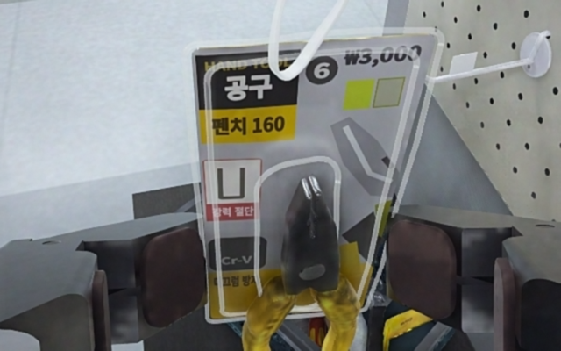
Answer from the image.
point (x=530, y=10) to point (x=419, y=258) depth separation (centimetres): 21.9
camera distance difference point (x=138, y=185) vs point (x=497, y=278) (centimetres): 180.4
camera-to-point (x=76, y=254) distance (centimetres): 13.6
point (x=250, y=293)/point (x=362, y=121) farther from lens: point (x=250, y=293)
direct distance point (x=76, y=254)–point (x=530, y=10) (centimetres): 38.1
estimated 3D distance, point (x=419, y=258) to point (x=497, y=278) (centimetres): 4.6
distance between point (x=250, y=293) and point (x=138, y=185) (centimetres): 179.1
